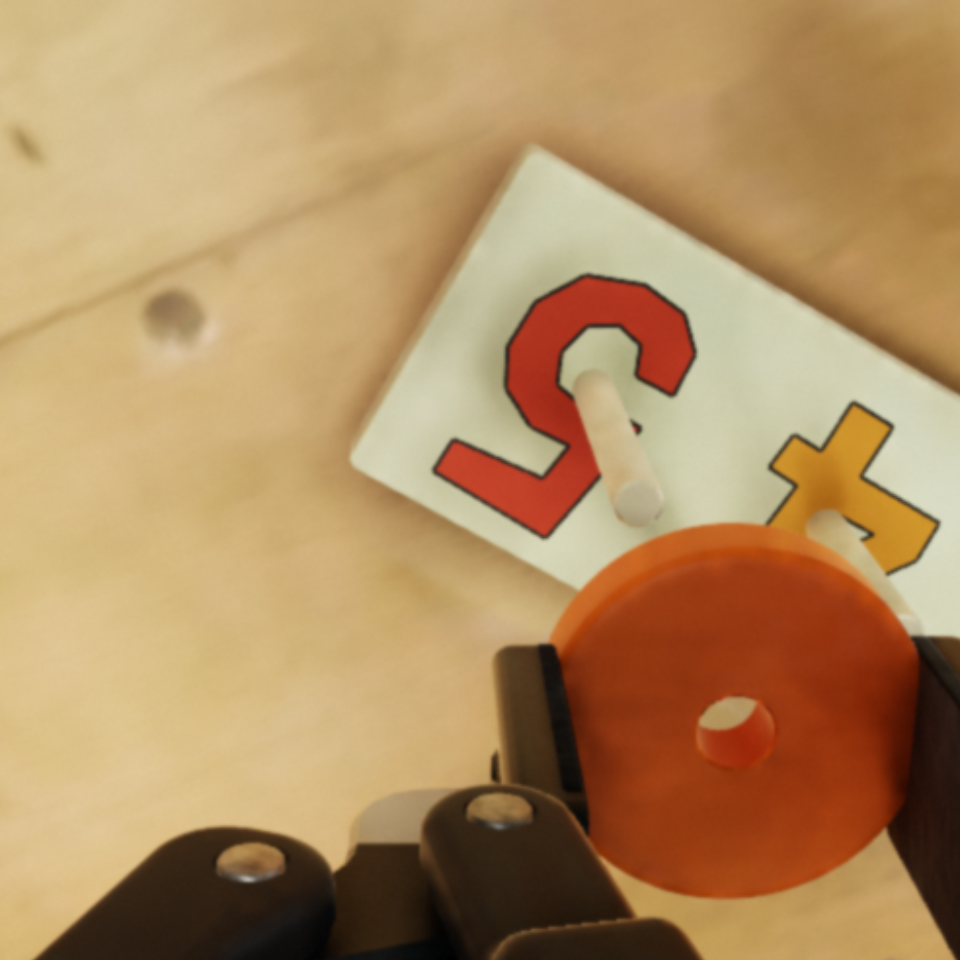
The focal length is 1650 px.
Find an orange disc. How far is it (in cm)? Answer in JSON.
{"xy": [658, 787], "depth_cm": 16.3}
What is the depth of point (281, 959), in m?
0.113
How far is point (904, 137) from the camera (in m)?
0.240
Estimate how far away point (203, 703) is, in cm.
27.5
